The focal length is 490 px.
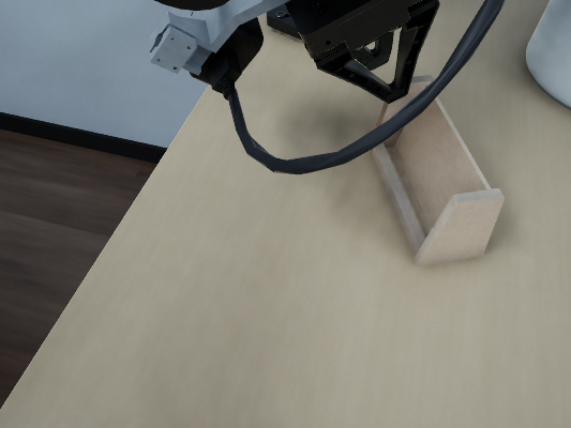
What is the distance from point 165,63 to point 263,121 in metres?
0.139

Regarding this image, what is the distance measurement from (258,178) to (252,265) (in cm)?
7.1

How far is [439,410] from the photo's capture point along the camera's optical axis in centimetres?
24.5

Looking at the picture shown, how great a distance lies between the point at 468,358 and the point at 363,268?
0.077 m

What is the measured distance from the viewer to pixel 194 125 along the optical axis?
0.371m

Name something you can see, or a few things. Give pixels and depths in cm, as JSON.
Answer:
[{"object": "card holder", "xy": [447, 226], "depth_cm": 26.5}]

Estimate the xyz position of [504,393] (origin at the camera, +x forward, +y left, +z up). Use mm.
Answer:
(250, -113, -93)

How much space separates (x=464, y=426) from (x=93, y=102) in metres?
1.234

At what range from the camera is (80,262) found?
117.1 centimetres

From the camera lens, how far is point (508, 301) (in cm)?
28.3

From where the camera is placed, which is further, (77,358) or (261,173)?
(261,173)

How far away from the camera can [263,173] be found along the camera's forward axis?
1.122 ft

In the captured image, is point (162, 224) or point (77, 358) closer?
point (77, 358)

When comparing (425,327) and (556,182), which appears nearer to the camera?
(425,327)

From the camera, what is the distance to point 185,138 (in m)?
0.363

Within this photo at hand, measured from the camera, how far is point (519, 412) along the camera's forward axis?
245mm

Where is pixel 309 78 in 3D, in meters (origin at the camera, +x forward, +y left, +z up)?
(0.407, -0.020, 0.113)

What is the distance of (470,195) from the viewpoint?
25.3 cm
